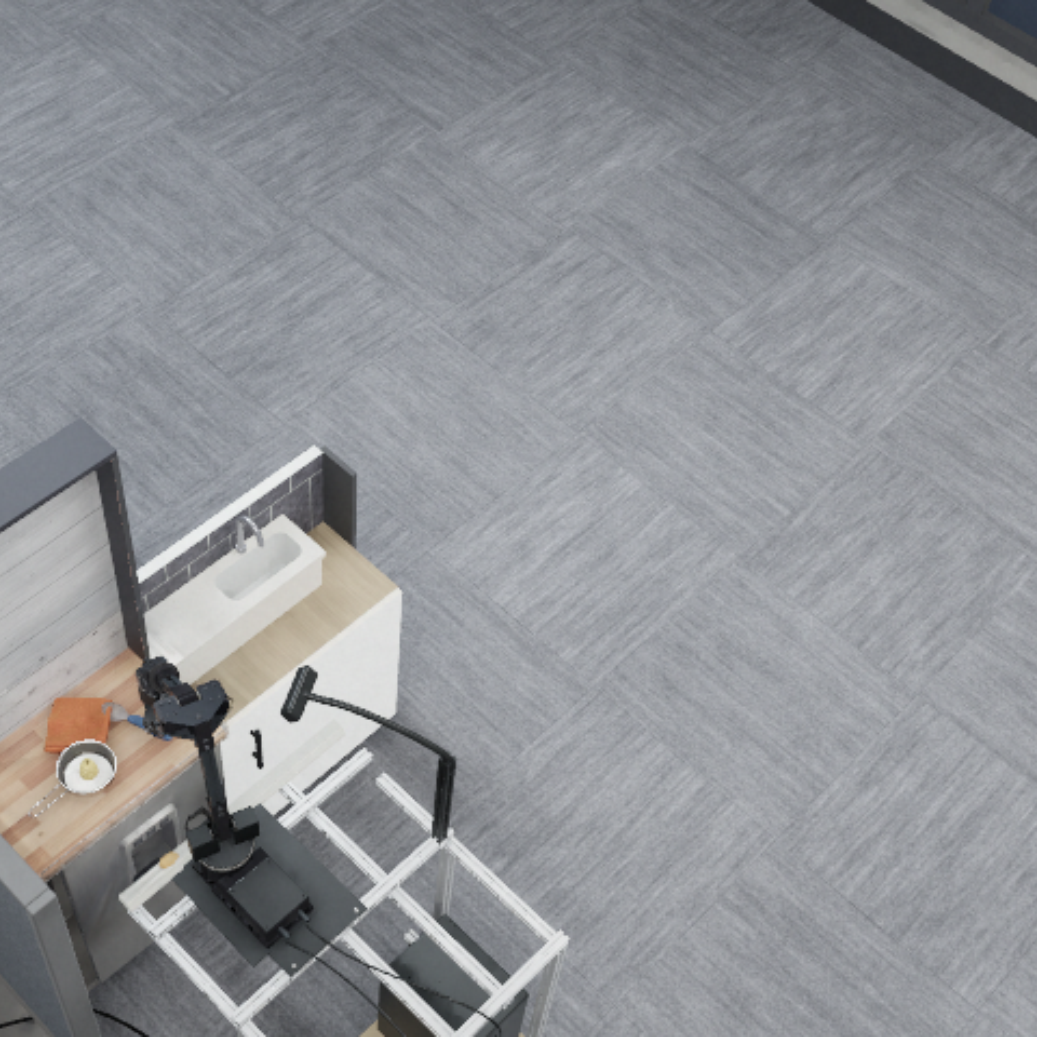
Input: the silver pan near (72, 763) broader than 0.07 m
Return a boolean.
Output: true
